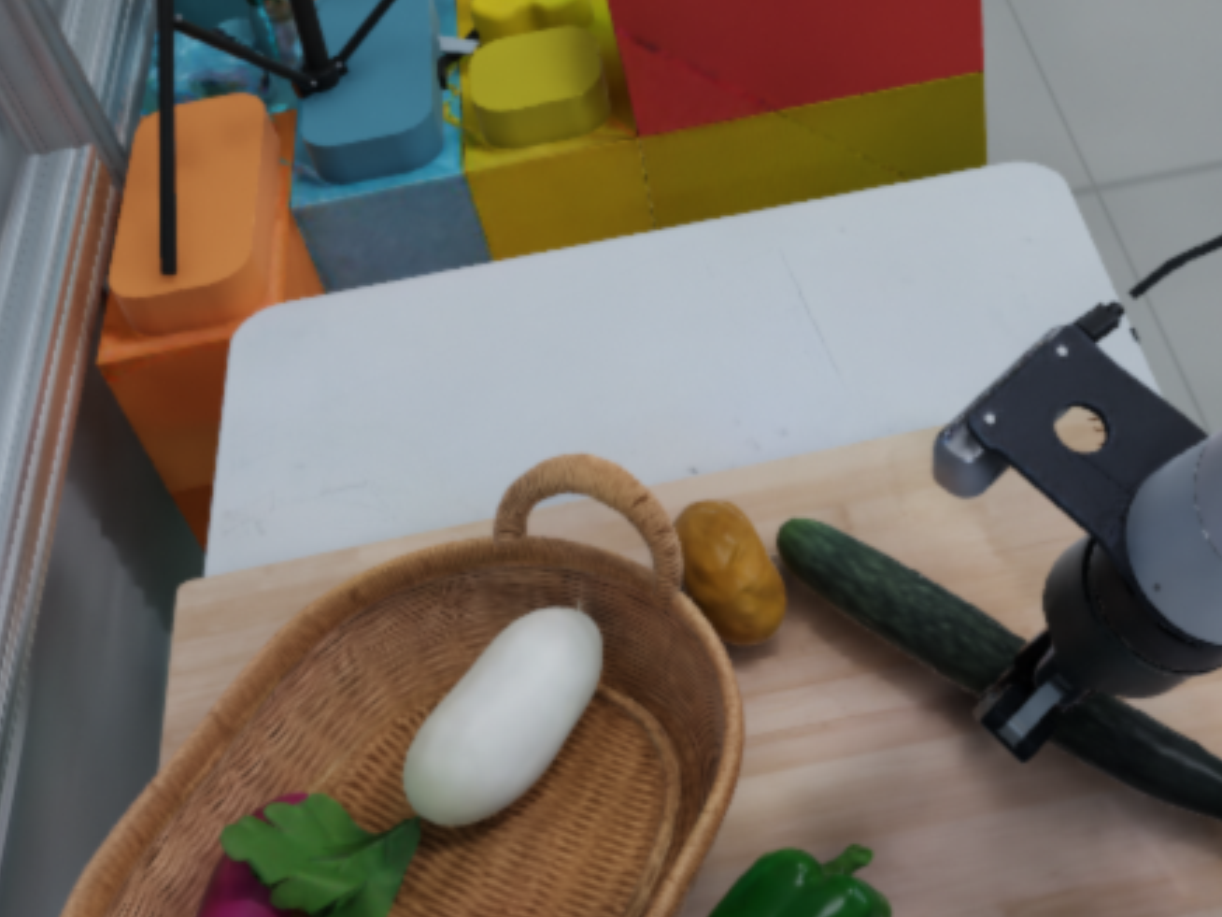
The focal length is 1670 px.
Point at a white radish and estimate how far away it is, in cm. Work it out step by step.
Pixel: (354, 887)
Opposite edges: (296, 908), (602, 669)
Size in pixels = sqrt((602 - 296)^2 + (908 - 669)^2) = 388 px
Real size: about 18.6 cm
Distance = focal length * real size / size in pixels = 1670 * 18.6 / 388 = 80.1 cm
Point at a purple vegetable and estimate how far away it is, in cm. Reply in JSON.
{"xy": [234, 898], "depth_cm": 79.0}
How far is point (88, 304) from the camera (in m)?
1.395
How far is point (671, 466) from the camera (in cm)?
102.3
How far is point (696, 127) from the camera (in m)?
1.440
